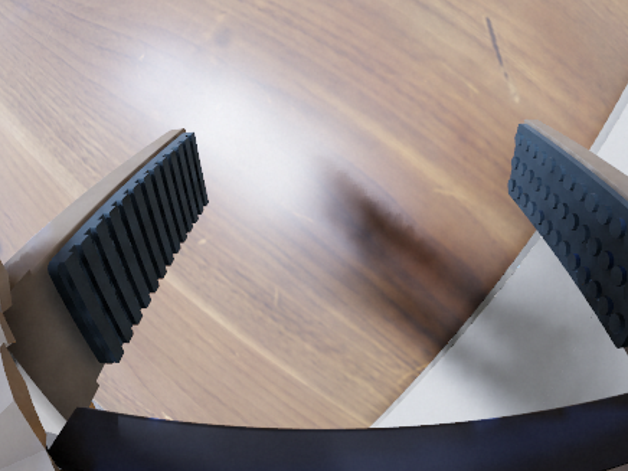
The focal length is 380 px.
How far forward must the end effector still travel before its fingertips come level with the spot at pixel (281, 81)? 6.1 centimetres
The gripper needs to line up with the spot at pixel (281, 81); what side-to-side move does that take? 2.8 centimetres left
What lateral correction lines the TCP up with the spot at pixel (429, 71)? 3.1 centimetres right
